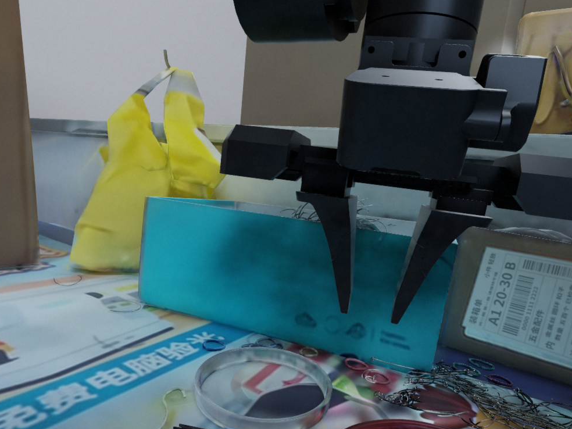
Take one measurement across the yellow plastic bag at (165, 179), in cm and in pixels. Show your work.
Actual span ≈ 14.4 cm
Endpoints: (106, 162), (215, 194)
Span in the image = √((215 - 106)² + (194 - 162)²) = 114 px
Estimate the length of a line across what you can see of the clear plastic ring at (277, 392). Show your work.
Actual span ≈ 8.2 cm
Endpoints: (194, 392), (332, 392)
Span in the image = 332 - 194 = 138 px
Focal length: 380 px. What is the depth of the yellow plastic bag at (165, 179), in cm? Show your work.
Depth = focal length · actual span / span in the image = 380 · 14.4 / 114 = 48.0 cm
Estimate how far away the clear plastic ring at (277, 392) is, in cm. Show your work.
Depth = focal length · actual span / span in the image = 380 · 8.2 / 138 = 22.6 cm
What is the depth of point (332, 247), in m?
0.216
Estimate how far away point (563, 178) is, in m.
0.168
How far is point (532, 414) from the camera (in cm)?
24.4
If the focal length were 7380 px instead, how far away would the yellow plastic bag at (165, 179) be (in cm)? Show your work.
Depth = focal length · actual span / span in the image = 7380 · 14.4 / 114 = 932.2 cm
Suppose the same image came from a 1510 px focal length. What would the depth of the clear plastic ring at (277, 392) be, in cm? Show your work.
Depth = focal length · actual span / span in the image = 1510 · 8.2 / 138 = 89.7 cm
